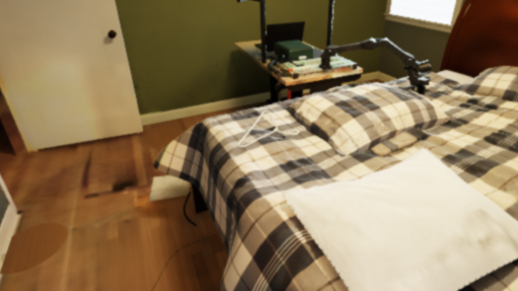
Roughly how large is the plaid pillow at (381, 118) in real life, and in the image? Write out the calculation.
Real size ≈ 65.9 cm
Edge pixels: (313, 134), (437, 106)
Size in the image = √((437 − 313)² + (134 − 106)²) = 127 px
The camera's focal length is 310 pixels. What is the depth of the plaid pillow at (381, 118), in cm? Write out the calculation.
Depth = focal length × real size / size in the image = 310 × 65.9 / 127 = 160.9 cm
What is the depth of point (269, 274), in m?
0.90
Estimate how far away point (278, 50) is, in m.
2.34
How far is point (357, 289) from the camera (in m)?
0.73
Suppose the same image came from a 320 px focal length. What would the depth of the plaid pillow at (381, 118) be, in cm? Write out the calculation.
Depth = focal length × real size / size in the image = 320 × 65.9 / 127 = 166.0 cm
